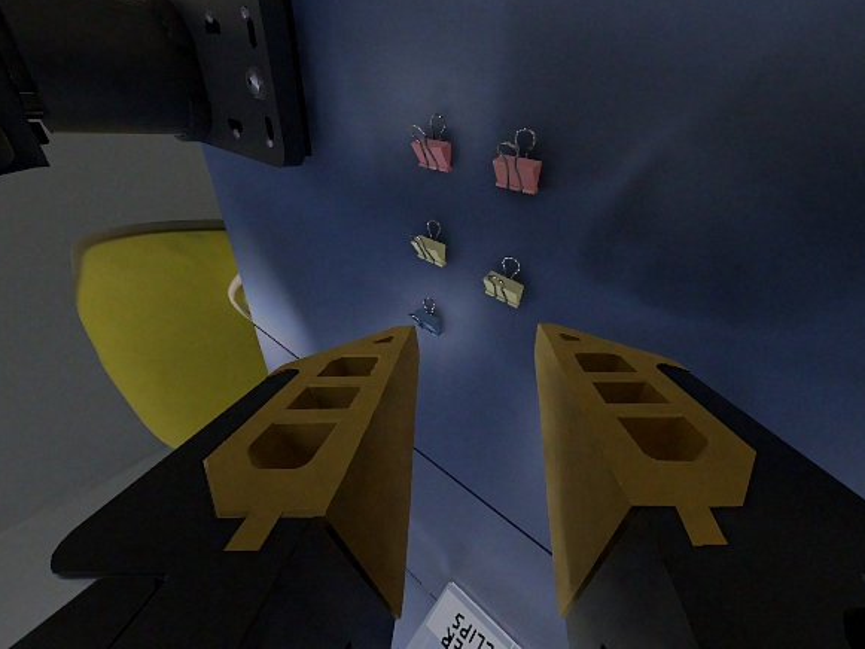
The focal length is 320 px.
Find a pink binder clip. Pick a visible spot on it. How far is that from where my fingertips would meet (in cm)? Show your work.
Where the fingertips would meet: pixel (476, 335), depth ≈ 9.8 cm
Pink binder clip: pixel (512, 177), depth ≈ 10.4 cm
Forward = object depth - fingertip depth = 10.4 - 9.8 = 0.6 cm
Right of the fingertips ≈ 1.2 cm
Down from the fingertips ≈ -5.0 cm
Straight-line distance = √(forward² + right² + down²) = √(0.6² + 1.2² + (-5.0)²) = 5.2 cm
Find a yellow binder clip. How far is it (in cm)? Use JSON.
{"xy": [429, 247], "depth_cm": 13.4}
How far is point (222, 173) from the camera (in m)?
0.242
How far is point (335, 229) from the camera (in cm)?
18.2
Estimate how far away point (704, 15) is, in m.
0.070
